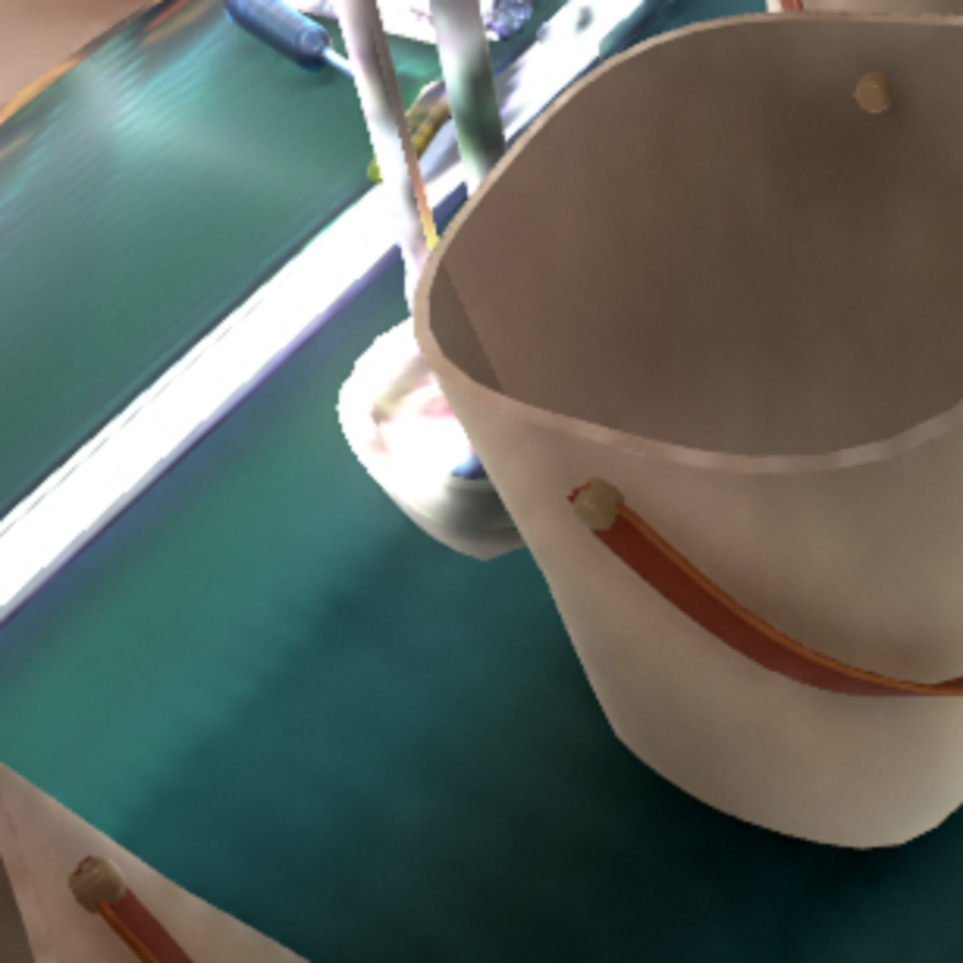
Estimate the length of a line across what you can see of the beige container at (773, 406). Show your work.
Physical size ≈ 16.9 cm
Edge pixels: (773, 830), (781, 12)
Apparent size = sqrt((781 - 773)^2 + (830 - 12)^2) = 818 px
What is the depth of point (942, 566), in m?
0.162
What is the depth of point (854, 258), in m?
0.234
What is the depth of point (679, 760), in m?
0.253
